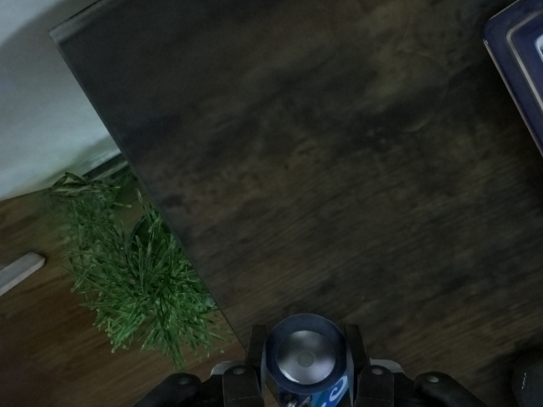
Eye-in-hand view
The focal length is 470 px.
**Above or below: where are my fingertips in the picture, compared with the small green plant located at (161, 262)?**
Below.

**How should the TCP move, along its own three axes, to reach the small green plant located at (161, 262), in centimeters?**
17.8 centimeters to the left / 8.7 centimeters down / 37.2 centimeters forward.

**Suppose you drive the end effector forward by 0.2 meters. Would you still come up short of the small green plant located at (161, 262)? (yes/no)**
Yes.

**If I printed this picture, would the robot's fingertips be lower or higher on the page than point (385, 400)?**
Higher.

